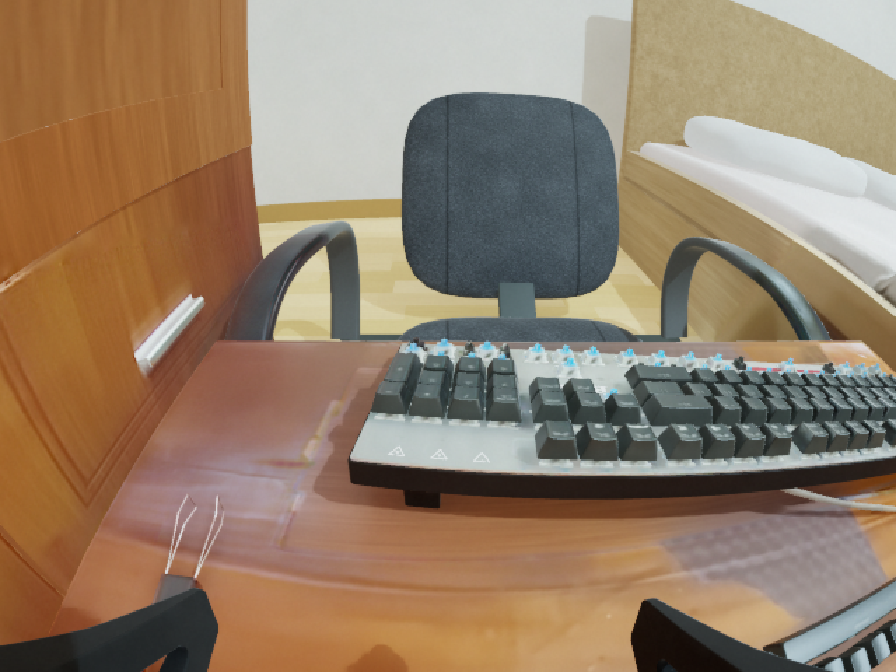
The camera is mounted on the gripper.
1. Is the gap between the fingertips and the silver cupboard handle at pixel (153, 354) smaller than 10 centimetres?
no
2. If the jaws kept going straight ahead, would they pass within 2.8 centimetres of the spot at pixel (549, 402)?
no
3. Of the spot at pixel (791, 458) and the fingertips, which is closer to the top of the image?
the spot at pixel (791, 458)
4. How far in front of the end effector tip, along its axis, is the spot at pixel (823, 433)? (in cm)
9.3 centimetres
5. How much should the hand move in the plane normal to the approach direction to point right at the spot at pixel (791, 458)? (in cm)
right by 19.1 centimetres, down by 1.9 centimetres
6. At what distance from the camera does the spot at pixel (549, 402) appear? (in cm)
21.1 centimetres
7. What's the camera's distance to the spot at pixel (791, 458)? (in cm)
18.2 centimetres
